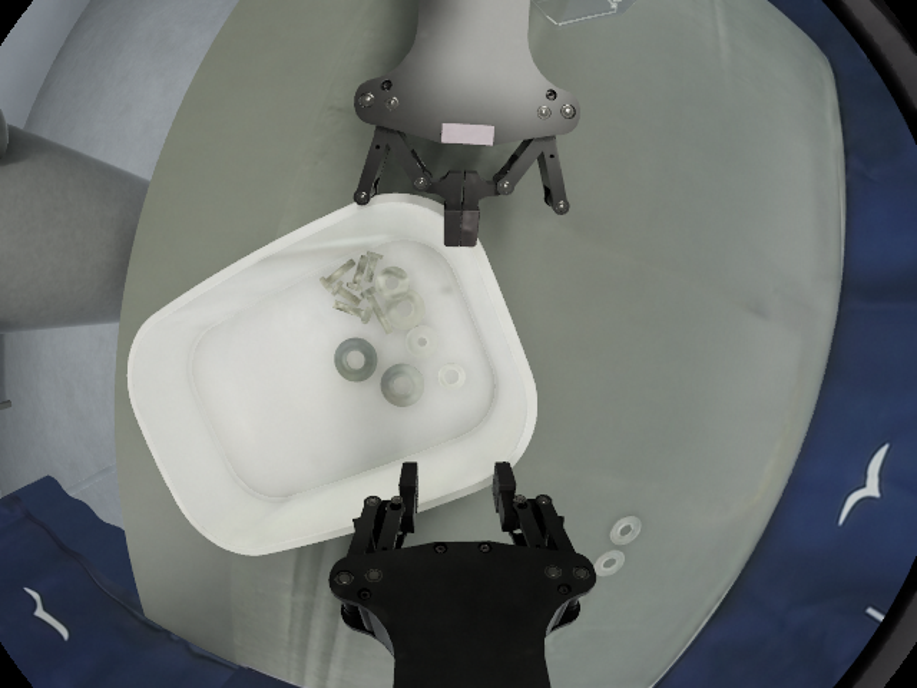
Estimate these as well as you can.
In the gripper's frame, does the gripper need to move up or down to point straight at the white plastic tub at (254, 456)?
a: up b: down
b
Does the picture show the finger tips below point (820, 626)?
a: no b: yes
a
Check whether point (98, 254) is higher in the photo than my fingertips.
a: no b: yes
b
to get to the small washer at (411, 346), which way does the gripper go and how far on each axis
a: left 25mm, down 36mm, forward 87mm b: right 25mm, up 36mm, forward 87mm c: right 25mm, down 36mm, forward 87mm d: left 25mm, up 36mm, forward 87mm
d
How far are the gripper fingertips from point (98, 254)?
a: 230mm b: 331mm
b
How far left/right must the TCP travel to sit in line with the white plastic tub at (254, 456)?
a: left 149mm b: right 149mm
a
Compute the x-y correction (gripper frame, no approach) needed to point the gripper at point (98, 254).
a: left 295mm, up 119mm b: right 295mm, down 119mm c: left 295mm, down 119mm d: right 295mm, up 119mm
a
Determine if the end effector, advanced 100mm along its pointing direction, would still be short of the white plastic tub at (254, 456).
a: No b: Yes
a
